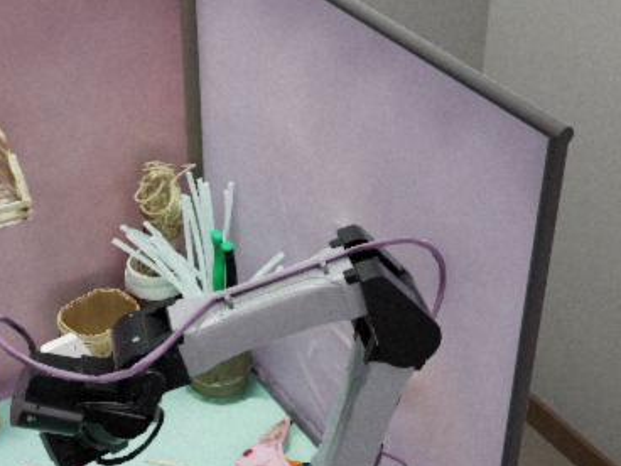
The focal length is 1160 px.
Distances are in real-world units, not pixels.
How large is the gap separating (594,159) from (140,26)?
1093 millimetres

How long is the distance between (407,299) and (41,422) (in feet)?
1.18

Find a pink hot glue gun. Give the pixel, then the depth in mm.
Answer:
(265,461), 1517 mm

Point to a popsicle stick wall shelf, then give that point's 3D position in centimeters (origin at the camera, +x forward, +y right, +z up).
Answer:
(21, 200), at (145.6, -36.2, 4.1)

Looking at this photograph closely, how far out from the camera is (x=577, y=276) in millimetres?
2416

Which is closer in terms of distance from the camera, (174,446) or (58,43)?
(58,43)

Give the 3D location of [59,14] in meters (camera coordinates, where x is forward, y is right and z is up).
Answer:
(1.450, -0.314, 0.274)

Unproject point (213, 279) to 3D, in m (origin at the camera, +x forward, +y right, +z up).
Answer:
(1.602, -0.134, -0.064)

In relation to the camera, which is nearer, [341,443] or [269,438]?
[341,443]

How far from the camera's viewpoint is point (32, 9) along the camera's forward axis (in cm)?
142.7

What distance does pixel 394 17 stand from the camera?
2.28m

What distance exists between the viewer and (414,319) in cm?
110.6

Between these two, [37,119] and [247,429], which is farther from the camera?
[247,429]

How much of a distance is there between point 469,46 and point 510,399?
1.42 metres

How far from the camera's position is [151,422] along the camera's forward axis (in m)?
1.13

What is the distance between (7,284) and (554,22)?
3.971ft

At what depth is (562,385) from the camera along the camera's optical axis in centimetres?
256.8

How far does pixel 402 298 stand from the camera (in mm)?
1087

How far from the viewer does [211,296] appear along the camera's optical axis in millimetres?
1111
